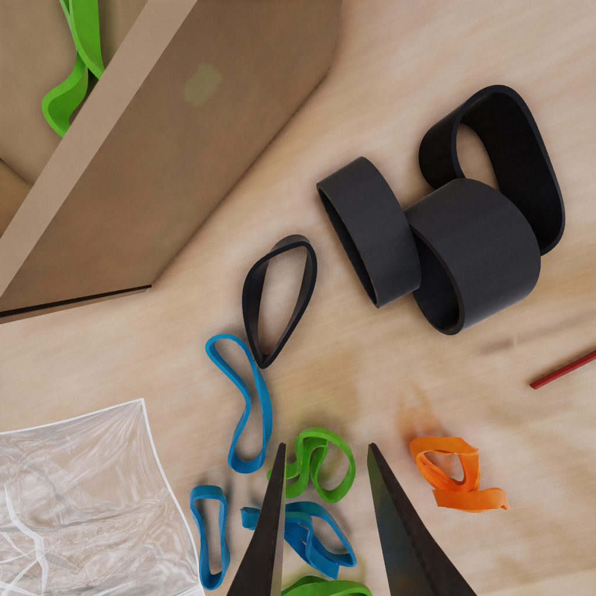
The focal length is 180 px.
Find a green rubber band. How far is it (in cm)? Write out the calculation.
Pixel: (294, 492)
Endpoints: (294, 461), (355, 468)
Size in pixels = √((355 − 294)² + (468 − 461)²) = 61 px
Actual size ≈ 3.0 cm
Depth = focal length × actual size / size in pixels = 180 × 3.0 / 61 = 8.9 cm
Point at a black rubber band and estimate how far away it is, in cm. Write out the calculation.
Pixel: (350, 191)
Endpoints: (342, 167), (405, 294)
Size in pixels = √((405 − 342)² + (294 − 167)²) = 142 px
Actual size ≈ 4.8 cm
Depth = focal length × actual size / size in pixels = 180 × 4.8 / 142 = 6.1 cm
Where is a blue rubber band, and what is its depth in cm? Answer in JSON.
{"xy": [240, 384], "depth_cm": 8.3}
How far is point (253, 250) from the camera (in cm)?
7.5
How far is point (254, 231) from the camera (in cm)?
7.3
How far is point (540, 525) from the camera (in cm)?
10.8
